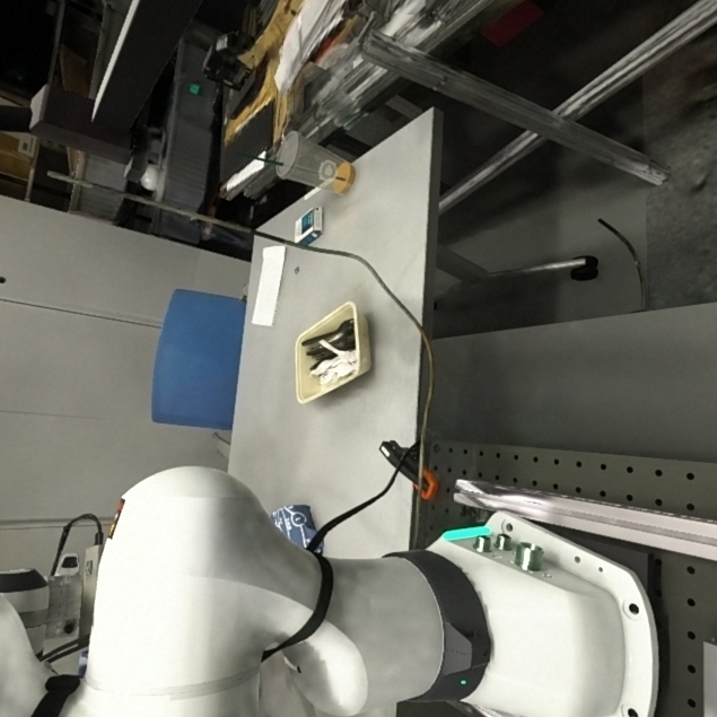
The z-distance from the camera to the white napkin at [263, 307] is 1383 mm.
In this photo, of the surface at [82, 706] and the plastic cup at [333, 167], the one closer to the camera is the surface at [82, 706].
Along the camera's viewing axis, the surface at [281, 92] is 1277 mm out.
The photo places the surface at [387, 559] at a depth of 450 mm.
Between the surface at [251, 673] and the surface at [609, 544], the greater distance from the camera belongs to the surface at [609, 544].
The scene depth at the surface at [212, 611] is 309 mm.
